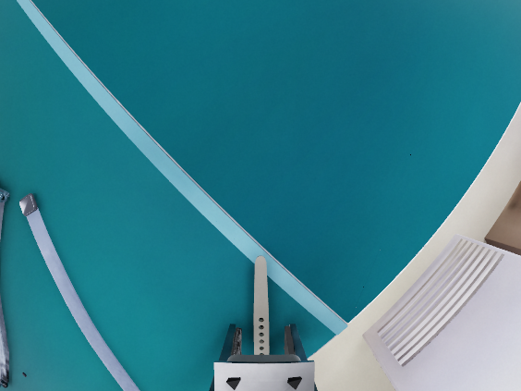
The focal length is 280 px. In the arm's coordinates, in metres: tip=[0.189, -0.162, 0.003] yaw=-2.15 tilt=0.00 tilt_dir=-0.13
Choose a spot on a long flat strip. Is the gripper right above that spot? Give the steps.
Long flat strip: pixel (108, 361)
Spot straight below the gripper: (262, 331)
Offset right in the picture ≈ -0.122 m
Offset up in the picture ≈ -0.043 m
Picture right, in the arm's axes = (cos(yaw), sin(yaw)) = (cos(-2.15), sin(-2.15)) = (-0.547, -0.837)
Picture up, in the arm's axes = (-sin(yaw), cos(yaw)) = (0.837, -0.547)
Move = offset right * picture right + offset up * picture up = -0.122 * (-0.547, -0.837) + (-0.043) * (0.837, -0.547) = (0.031, 0.126) m
Target = tip + move = (0.189, -0.162) + (0.031, 0.126) = (0.220, -0.036) m
Distance to move = sqrt(0.031^2 + 0.126^2) = 0.130 m
Lined up (within 0.02 m)? 0.130 >= 0.02, so no
